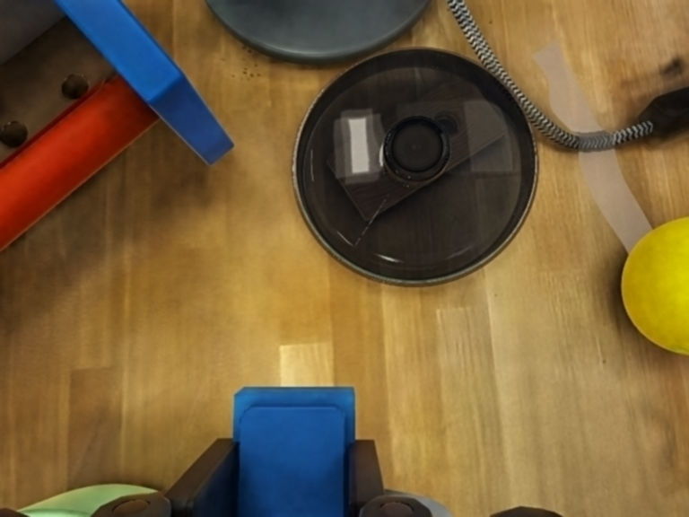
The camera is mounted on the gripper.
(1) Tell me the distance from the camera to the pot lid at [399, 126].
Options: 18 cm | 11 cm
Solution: 18 cm
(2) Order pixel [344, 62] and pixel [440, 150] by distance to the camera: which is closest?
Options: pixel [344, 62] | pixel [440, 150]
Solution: pixel [440, 150]
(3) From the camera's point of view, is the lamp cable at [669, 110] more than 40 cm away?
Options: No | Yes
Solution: No
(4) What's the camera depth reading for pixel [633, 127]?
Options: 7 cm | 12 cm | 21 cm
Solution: 21 cm
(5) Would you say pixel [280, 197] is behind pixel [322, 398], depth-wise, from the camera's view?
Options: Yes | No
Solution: Yes
